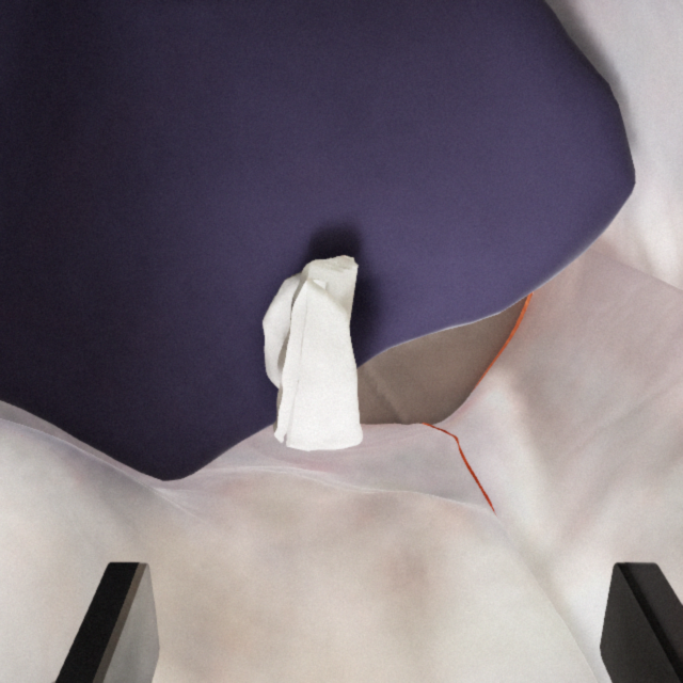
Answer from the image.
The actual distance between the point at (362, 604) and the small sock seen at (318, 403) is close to 14 cm.
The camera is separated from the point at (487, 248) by 33 cm.
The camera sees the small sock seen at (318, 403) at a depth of 30 cm.
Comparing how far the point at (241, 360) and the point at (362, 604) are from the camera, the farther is the point at (362, 604).
